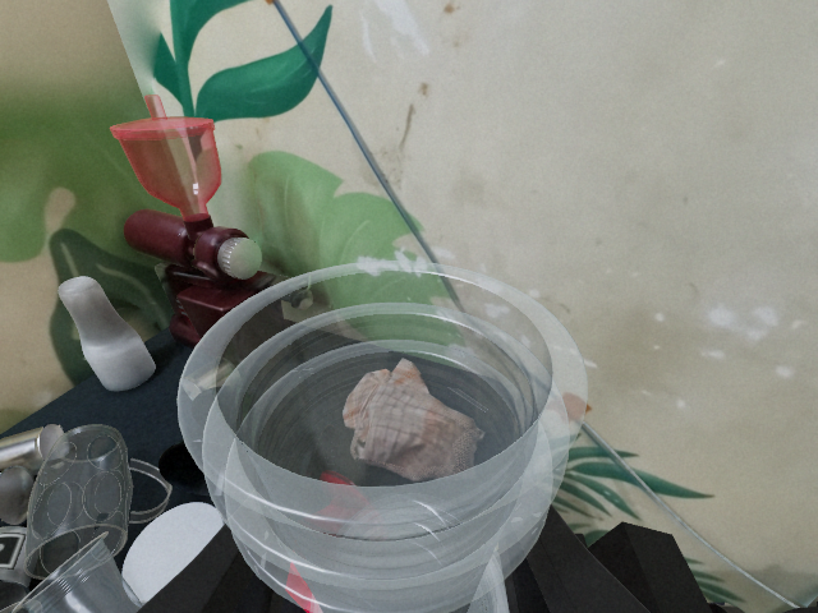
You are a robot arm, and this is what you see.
fingertip line-up move for the spot at <191, 479>:
Left: 23 cm and down: 27 cm
jaws-to-spot at <157, 493> translation:
Left: 27 cm, down: 29 cm and forward: 17 cm
forward distance from the gripper tips along the gripper's axis to the spot at <151, 580>:
9 cm
sensor-to-spot at <191, 479> distance:
39 cm
